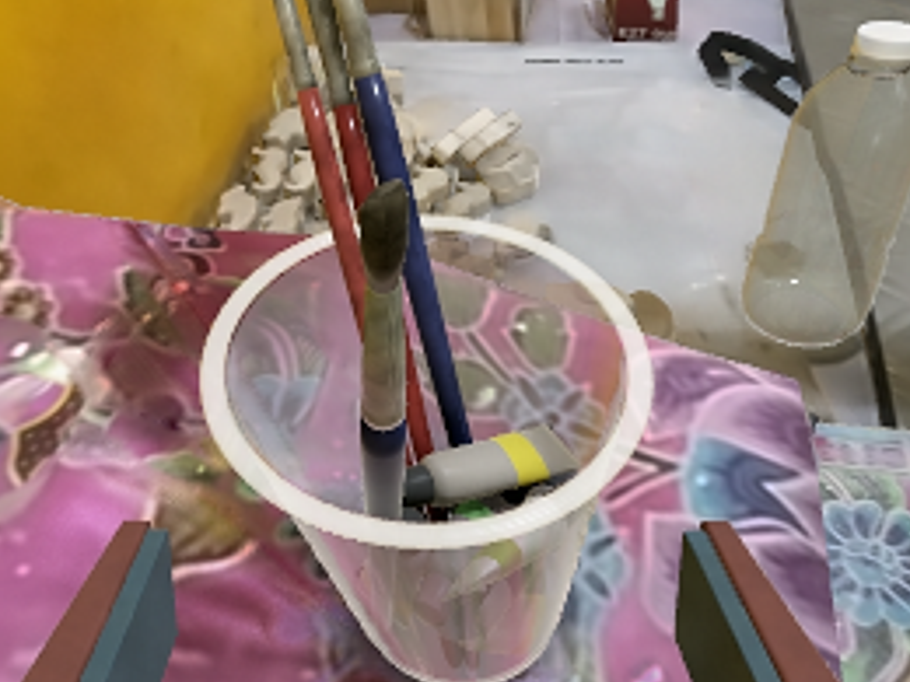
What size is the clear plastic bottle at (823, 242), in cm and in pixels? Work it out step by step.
Actual span ≈ 20.7 cm
Edges: (789, 345), (882, 66)
Apparent span = √((882 − 789)² + (345 − 66)²) = 294 px
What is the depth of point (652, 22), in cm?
113.9
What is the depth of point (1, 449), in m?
0.242
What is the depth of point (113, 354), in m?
0.267
